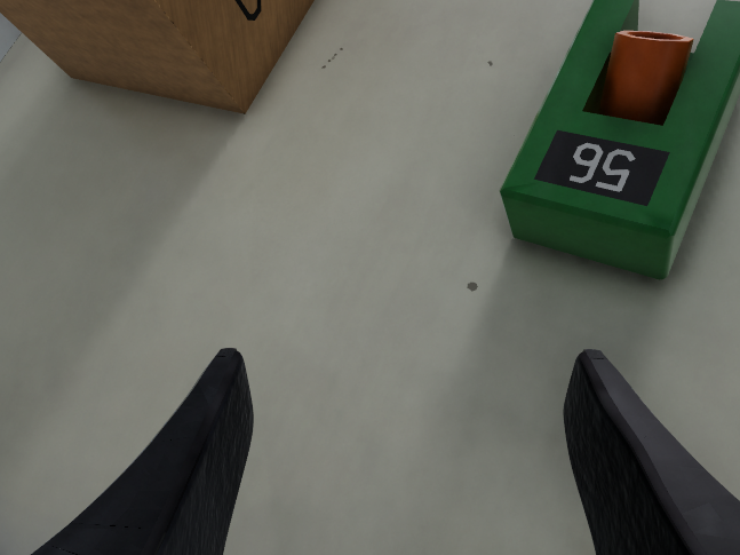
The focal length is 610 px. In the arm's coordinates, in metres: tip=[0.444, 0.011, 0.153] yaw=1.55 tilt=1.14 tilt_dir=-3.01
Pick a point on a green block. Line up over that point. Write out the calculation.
Green block: at (591, 179)
Where the gripper would land: (474, 440)
Gap right in the image: about 0.047 m
Gap up in the image: about 0.073 m
Image right, in the arm's axes = (cos(yaw), sin(yaw)) = (cos(1.55), sin(1.55)) = (0.021, 1.000)
Image up, in the arm's axes = (-sin(yaw), cos(yaw)) = (-1.000, 0.021)
Move = gap right * image right + gap up * image up = 0.047 * (0.021, 1.000) + 0.073 * (-1.000, 0.021) = (-0.072, 0.049) m
Target = tip + move = (0.444, 0.011) + (-0.072, 0.049) = (0.372, 0.060) m
Distance to move = sqrt((-0.072)^2 + 0.049^2) = 0.087 m
Lined up already (within 0.02 m)? 0.087 >= 0.02, so no
